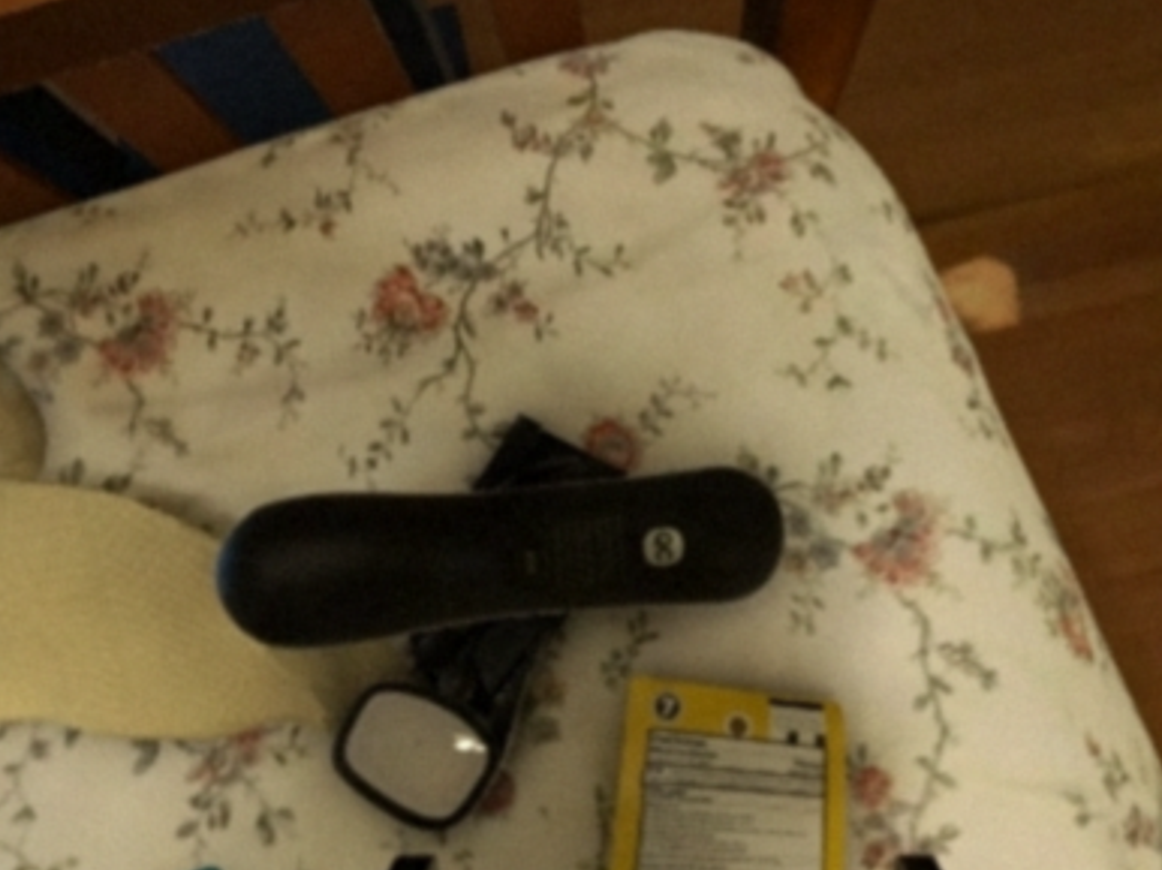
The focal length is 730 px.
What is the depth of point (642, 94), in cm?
33.6
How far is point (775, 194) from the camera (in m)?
0.329
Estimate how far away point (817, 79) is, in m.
0.430
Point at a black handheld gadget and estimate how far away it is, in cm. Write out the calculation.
Location: (717, 534)
Edge pixels: (213, 583), (785, 519)
Size in the image = √((785 − 213)² + (583 − 519)²) = 576 px
Actual size ≈ 18.8 cm
Distance from the camera = focal length × actual size ÷ size in the image = 730 × 18.8 ÷ 576 = 23.8 cm
